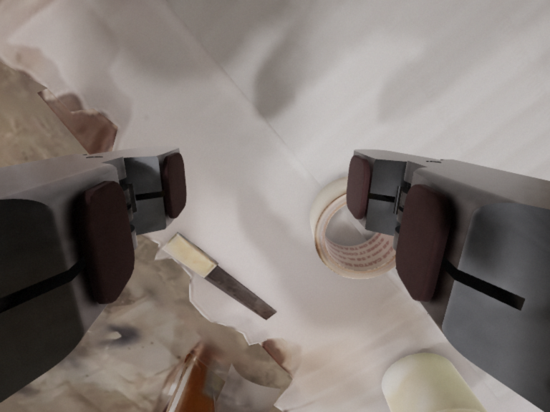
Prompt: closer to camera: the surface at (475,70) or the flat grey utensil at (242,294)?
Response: The surface at (475,70)

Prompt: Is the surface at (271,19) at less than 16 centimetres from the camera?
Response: Nope

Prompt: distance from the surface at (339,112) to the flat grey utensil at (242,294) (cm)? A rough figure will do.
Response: 24 centimetres

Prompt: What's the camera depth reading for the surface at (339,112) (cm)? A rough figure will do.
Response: 25 centimetres

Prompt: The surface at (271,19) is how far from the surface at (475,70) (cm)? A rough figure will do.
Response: 20 centimetres

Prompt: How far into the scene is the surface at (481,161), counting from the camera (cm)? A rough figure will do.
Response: 27 centimetres

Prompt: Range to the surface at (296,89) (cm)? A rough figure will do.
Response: 25 centimetres

